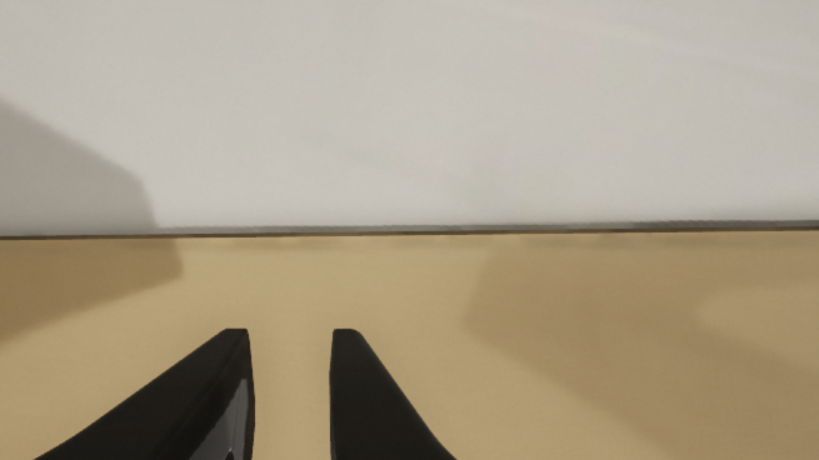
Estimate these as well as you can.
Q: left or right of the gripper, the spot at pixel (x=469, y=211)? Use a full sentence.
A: Compared with the jaws, the spot at pixel (x=469, y=211) is off to the right.
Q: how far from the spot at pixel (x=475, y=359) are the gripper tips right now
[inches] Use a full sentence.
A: The spot at pixel (x=475, y=359) lies roughly 1.6 inches from the fingertips.
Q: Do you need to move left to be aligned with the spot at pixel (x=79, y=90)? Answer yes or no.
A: yes
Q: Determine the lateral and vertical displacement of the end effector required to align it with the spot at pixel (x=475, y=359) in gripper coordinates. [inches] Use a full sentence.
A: In the gripper's own frame, pointing the fingers straight at the spot at pixel (x=475, y=359) calls for a shift of 1.1 inches right and 0.7 inches down.
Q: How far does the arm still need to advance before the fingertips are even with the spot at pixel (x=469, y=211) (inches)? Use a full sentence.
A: The spot at pixel (x=469, y=211) lies ahead of the gripper tips, along the gripper axis, by 1.3 inches.
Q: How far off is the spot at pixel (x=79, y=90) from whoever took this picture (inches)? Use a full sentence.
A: Along the camera's viewing axis, the spot at pixel (x=79, y=90) is 4.0 inches out.
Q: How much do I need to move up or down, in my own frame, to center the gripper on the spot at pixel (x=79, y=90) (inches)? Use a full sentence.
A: According to the wrist camera, the spot at pixel (x=79, y=90) sits relative to the claw's center line at 1.0 inches up.
